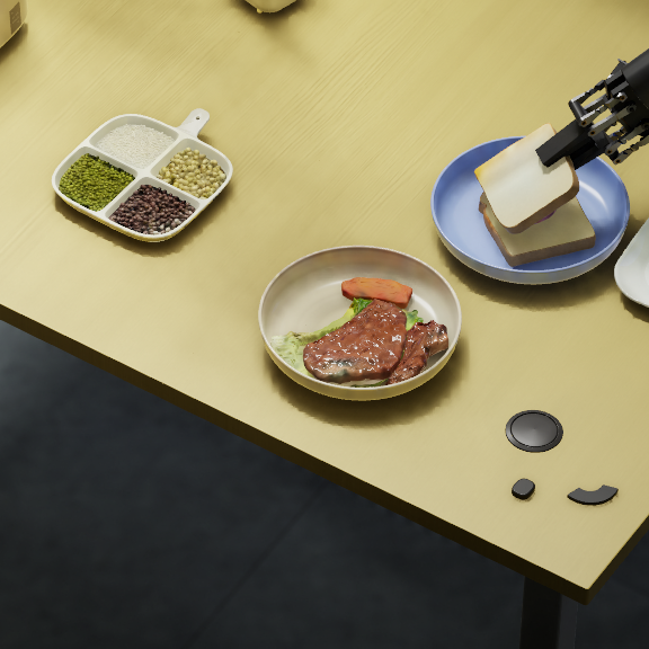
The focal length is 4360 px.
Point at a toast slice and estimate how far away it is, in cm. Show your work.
Position in the image: (512, 192)
Edges: (490, 206), (564, 156)
Size in the image = √((564 - 490)² + (206 - 156)²) = 89 px
True size ≈ 9.3 cm
Depth = focal length · true size / size in the image = 4360 · 9.3 / 89 = 455.6 cm
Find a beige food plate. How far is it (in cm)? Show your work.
Position in the image: (299, 290)
Edges: (259, 322), (461, 322)
Size in the image = 461 - 259 = 202 px
True size ≈ 20.7 cm
Depth = focal length · true size / size in the image = 4360 · 20.7 / 202 = 446.8 cm
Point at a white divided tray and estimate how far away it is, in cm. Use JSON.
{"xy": [185, 136], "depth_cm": 465.4}
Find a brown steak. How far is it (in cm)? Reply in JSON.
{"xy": [355, 349], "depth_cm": 440.4}
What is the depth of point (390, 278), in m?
4.52
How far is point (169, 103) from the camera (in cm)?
472.1
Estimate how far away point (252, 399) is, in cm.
440.9
